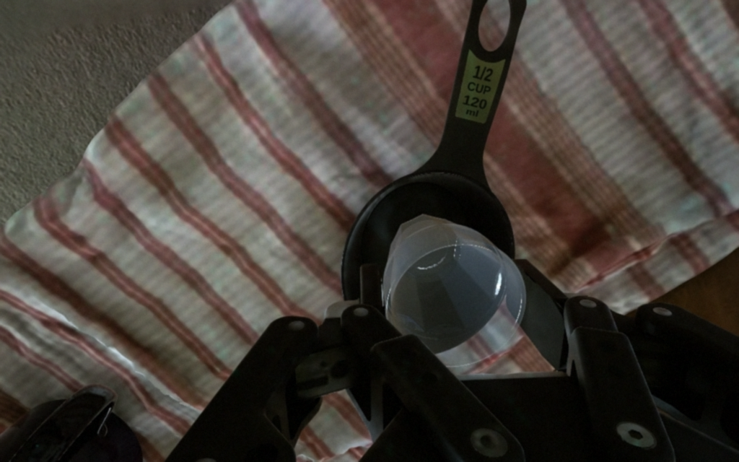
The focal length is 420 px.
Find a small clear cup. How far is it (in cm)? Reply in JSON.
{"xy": [444, 264], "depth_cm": 20.4}
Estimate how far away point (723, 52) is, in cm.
20.3
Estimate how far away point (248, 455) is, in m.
0.07
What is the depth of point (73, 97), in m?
0.95
